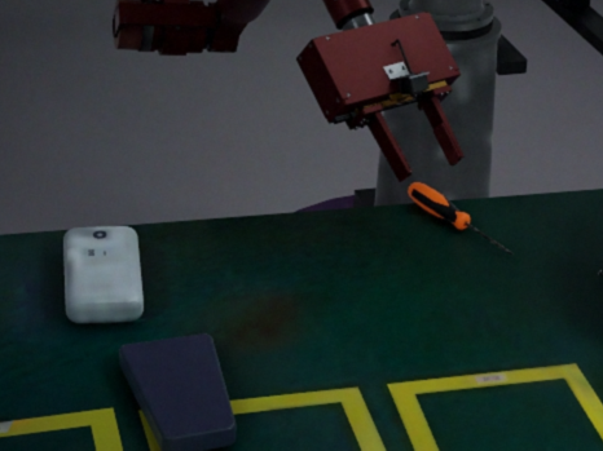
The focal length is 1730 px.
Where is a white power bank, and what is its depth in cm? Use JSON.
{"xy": [102, 293], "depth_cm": 163.3}
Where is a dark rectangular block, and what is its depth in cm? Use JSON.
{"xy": [167, 389], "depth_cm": 150.9}
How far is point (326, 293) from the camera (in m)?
1.710
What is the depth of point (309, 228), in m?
1.829
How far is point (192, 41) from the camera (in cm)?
222.5
